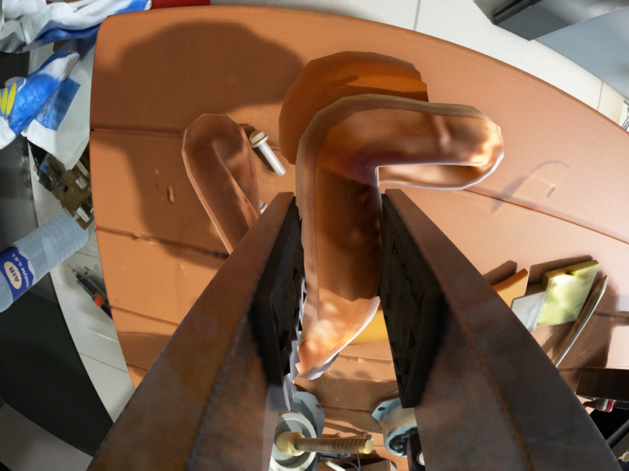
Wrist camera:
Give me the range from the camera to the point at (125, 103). roughly 0.118 metres
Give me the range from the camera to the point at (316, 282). roughly 0.073 metres
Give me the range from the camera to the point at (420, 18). roughly 0.372 metres
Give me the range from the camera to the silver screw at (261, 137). roughly 0.115 metres
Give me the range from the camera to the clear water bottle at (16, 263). roughly 0.352 metres
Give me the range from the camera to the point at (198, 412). roughly 0.020 metres
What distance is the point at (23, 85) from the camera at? roughly 0.209 metres
